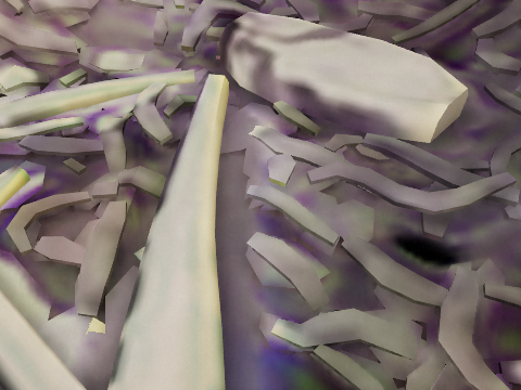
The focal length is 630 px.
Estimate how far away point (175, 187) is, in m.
0.14
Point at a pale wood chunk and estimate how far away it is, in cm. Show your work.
Pixel: (280, 68)
Edge pixels: (219, 39), (461, 113)
Apparent size = √((461 − 219)² + (113 − 39)²) = 253 px
True size ≈ 6.4 cm
Distance from the camera = focal length × true size ÷ apparent size = 630 × 6.4 ÷ 253 = 15.9 cm
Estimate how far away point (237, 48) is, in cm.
16.8
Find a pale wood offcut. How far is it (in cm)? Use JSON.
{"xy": [163, 324], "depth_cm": 11.9}
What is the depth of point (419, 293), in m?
0.13
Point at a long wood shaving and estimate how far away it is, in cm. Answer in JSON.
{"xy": [16, 112], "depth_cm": 16.7}
